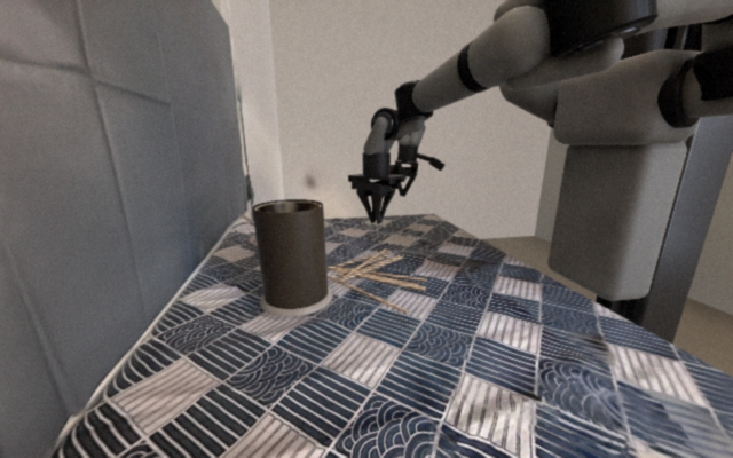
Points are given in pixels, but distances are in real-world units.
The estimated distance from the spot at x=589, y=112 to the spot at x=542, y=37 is 29.8 centimetres.
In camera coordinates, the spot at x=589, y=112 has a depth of 53.3 centimetres.
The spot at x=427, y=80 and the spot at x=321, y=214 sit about 26.4 centimetres from each other.
